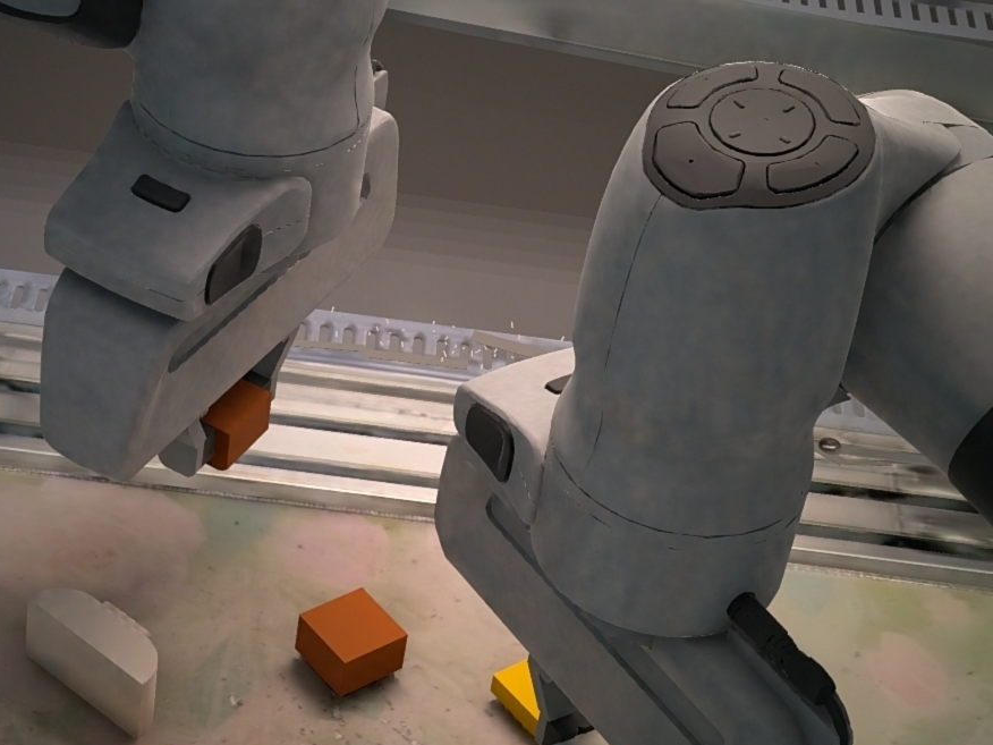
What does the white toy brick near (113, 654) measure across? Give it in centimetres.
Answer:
3.8
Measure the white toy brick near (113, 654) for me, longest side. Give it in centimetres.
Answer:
6.5
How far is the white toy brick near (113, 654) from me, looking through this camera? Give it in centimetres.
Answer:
101.3
